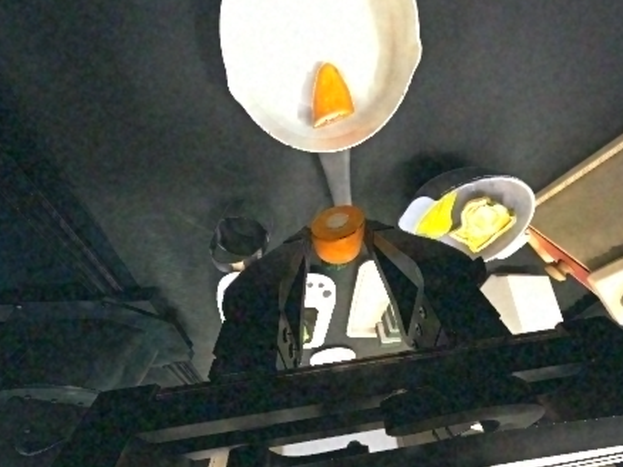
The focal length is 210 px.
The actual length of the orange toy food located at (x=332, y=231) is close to 1.8 in.
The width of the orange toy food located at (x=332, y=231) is 1.2 in.
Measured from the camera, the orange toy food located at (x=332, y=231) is 5.1 in away.
